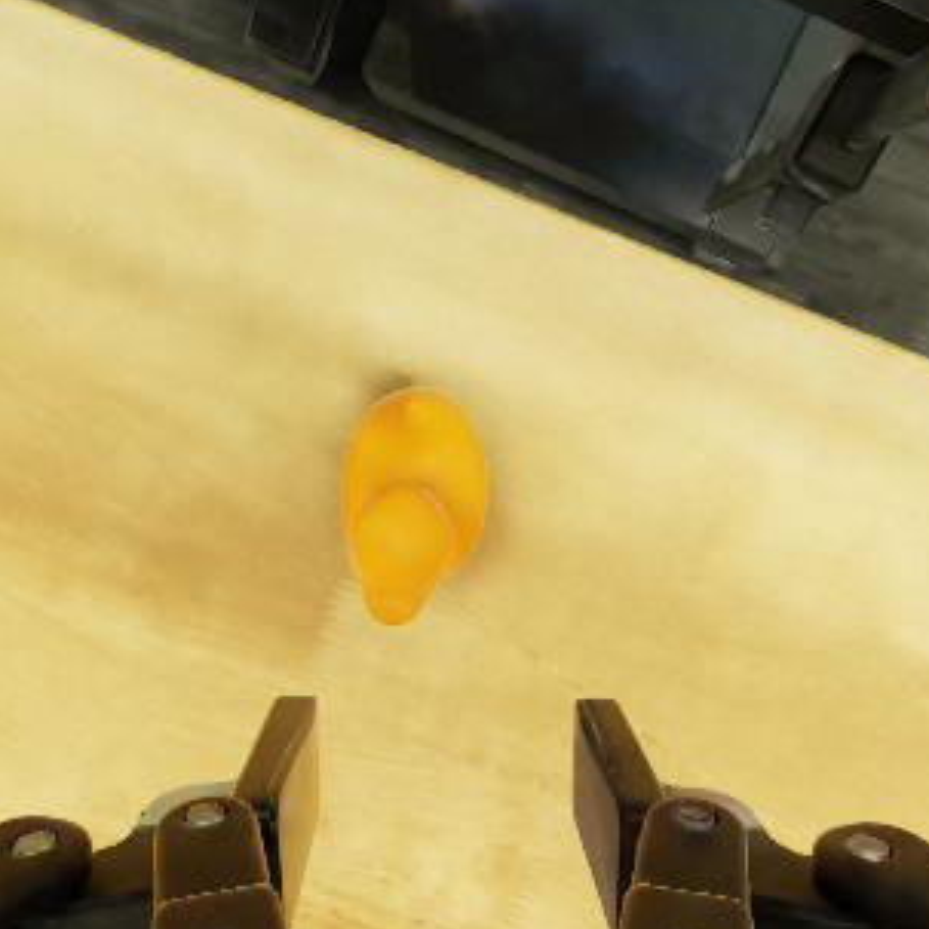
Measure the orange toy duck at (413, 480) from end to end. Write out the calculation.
Actual size ≈ 5.3 cm
Edge pixels: (413, 386), (413, 618)
Size in pixels = 618 - 386 = 232 px
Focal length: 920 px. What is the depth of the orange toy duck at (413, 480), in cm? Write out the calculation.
Distance from the camera = focal length * actual size / size in pixels = 920 * 5.3 / 232 = 21.0 cm
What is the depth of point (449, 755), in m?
0.259
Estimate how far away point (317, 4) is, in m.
0.807
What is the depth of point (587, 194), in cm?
92.3
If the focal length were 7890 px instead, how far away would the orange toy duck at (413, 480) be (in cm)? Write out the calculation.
Distance from the camera = focal length * actual size / size in pixels = 7890 * 5.3 / 232 = 180.2 cm
